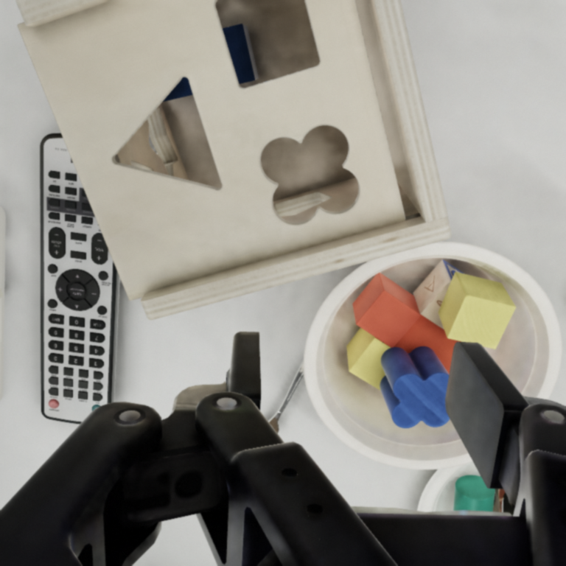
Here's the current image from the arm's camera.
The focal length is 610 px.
The depth of the yellow block seen at (360, 351) is 15.7 in.
The metal fork seen at (295, 383) has a depth from the camera of 17.2 in.
Relative to the camera, the blue block seen at (413, 374) sits at a depth of 14.0 in.
The camera's distance to the wooden letter block seen at (424, 298) comes out to 15.3 in.
The range from the camera to the spot at (453, 302) is 14.1 in.
Looking through the camera, the red cube seen at (383, 311) is about 15.0 in away.
In the depth comparison of the spot at (95, 328) and the spot at (222, 205), the closer one is the spot at (222, 205).
